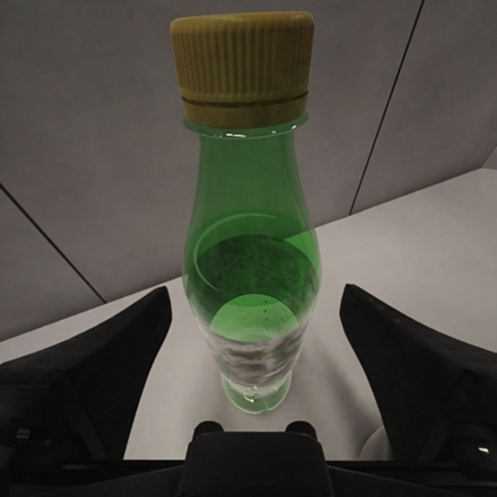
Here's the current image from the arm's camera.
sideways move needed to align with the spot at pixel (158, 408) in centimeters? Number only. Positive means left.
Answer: +8.7
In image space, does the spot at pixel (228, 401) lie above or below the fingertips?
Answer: below
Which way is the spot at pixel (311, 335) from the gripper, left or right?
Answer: right
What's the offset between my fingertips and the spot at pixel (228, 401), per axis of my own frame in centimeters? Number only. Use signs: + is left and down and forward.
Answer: [+2.2, +13.5, +2.8]
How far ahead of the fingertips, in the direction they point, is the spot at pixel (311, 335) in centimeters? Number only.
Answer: 8.5
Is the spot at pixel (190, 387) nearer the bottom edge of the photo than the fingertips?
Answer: yes
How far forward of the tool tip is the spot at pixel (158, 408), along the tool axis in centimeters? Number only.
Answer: 2.3
